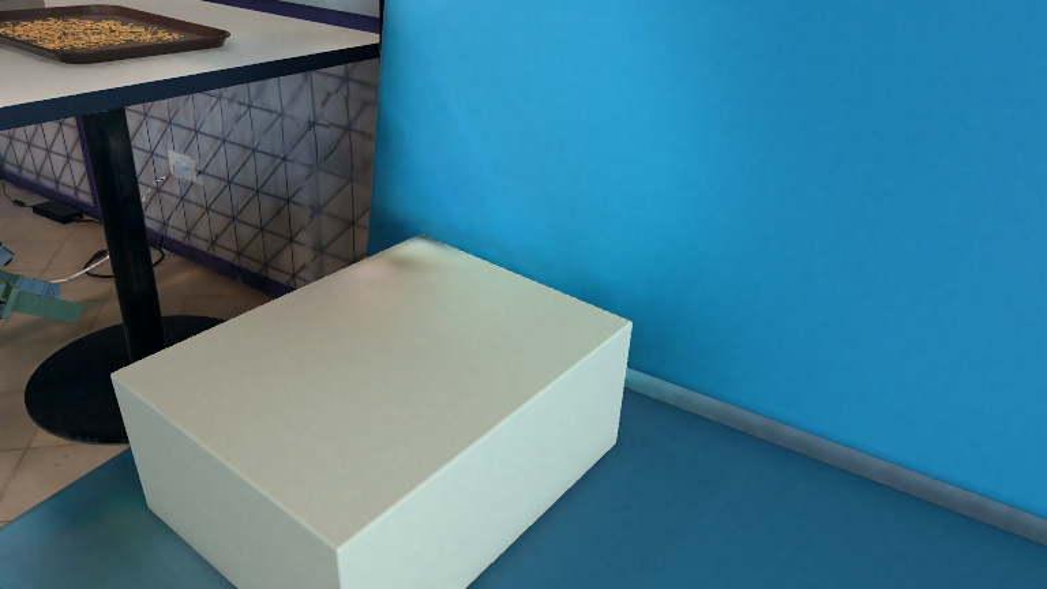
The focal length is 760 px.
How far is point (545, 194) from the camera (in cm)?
77.2
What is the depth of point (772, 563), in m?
0.61
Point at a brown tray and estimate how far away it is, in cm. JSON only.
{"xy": [190, 37], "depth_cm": 132.8}
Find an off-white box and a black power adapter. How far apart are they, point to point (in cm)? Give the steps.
Off-white box: at (487, 375), depth ~ 58.3 cm
Black power adapter: at (44, 210), depth ~ 238.4 cm
Gap across the image ~ 151.9 cm
Depth gap = 238.4 - 58.3 = 180.1 cm
Total distance = sqrt(gap across the image**2 + depth gap**2) = sqrt(151.9**2 + 180.1**2) = 235.6 cm
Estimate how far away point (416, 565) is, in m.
0.51
